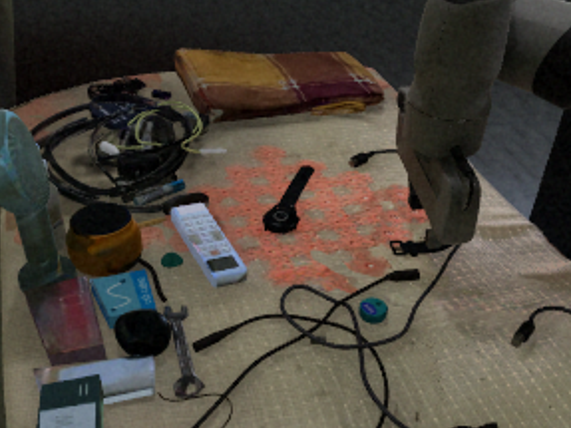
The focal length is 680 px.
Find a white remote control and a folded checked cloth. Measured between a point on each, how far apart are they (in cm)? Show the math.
White remote control: at (191, 217), depth ≈ 85.0 cm
Folded checked cloth: at (225, 92), depth ≈ 109.0 cm
Offset across the image ≈ 21.0 cm
Depth offset = 109.0 - 85.0 = 24.0 cm
Straight-line distance = sqrt(offset across the image^2 + depth offset^2) = sqrt(21.0^2 + 24.0^2) = 31.9 cm
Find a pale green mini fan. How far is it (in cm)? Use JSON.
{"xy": [22, 172], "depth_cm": 65.0}
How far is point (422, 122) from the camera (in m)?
0.705
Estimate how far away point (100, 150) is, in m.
0.971
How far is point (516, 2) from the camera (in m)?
0.695
